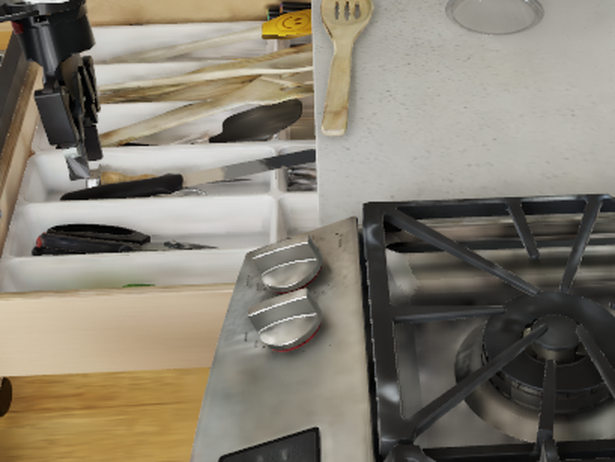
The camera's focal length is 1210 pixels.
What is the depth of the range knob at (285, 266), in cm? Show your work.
Physical size ≈ 5.5 cm
Opposite edges: (260, 275), (321, 254)
Size in the image = sqrt((321 - 260)^2 + (275 - 254)^2) = 65 px
Distance from the camera = focal length * physical size / size in the image = 1210 * 5.5 / 65 = 102.4 cm
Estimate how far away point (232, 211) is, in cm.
132.3
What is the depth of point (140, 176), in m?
1.37
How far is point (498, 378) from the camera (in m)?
0.95
